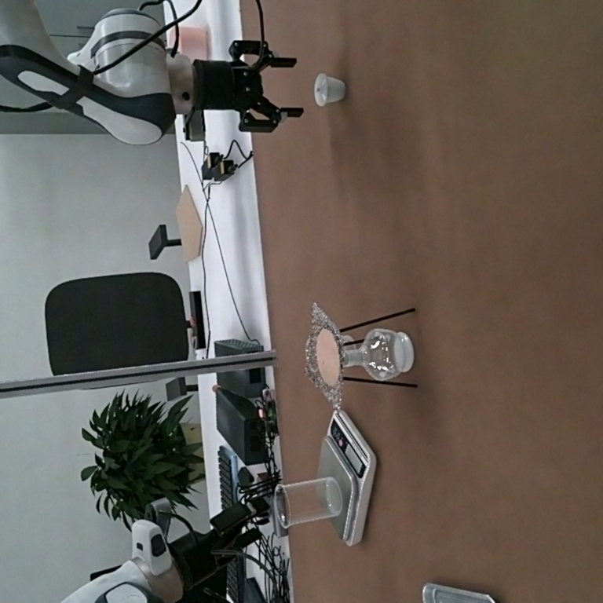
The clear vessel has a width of 0.07 m.
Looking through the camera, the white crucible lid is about 1.23 m away.
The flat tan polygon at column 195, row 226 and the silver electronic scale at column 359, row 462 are 1.16 m apart.
